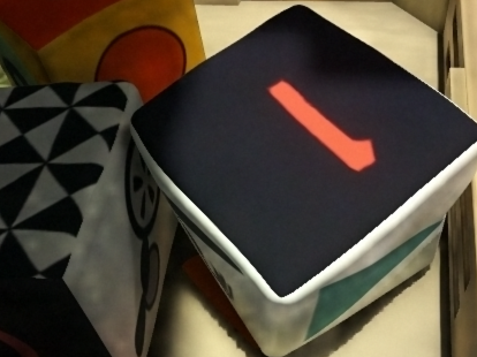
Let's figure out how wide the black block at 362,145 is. 3.3 in
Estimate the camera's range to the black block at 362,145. 5.9 in
